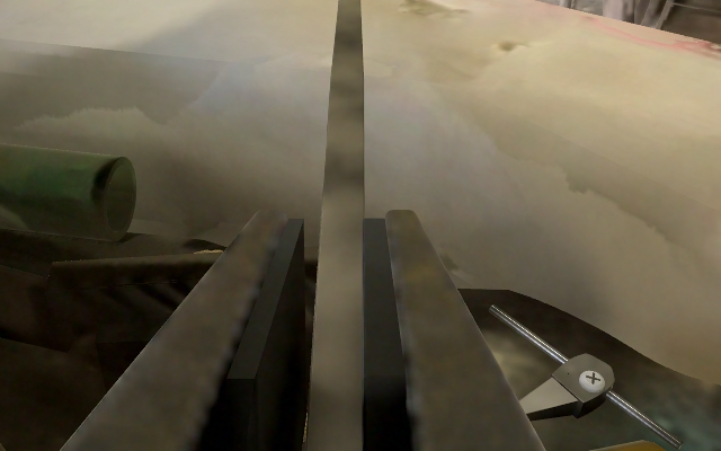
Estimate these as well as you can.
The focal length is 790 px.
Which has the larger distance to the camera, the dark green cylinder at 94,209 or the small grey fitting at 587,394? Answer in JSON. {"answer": "dark green cylinder"}
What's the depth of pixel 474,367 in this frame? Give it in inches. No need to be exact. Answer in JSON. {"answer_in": 2}
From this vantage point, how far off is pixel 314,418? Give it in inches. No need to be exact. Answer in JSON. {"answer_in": 4}
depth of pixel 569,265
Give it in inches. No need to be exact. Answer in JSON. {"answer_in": 12}
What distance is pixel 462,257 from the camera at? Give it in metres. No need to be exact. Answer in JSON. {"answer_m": 0.34}
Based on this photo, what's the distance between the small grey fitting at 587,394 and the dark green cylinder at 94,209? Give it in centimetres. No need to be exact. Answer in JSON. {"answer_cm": 20}
